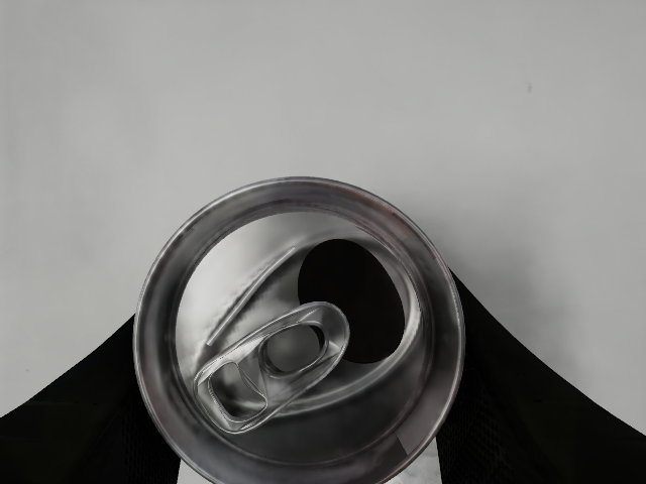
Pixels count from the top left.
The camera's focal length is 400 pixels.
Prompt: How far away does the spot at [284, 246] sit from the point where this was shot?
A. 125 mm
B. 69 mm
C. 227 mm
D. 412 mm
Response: B.

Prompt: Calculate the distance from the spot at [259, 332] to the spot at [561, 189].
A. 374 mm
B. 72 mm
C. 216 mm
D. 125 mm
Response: C.

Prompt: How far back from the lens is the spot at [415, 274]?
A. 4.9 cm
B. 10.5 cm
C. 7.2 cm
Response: C.

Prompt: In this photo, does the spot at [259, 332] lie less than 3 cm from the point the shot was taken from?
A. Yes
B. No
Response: B.

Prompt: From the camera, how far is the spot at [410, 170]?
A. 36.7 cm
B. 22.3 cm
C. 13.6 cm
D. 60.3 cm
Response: B.

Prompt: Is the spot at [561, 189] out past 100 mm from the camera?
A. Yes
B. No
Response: A.

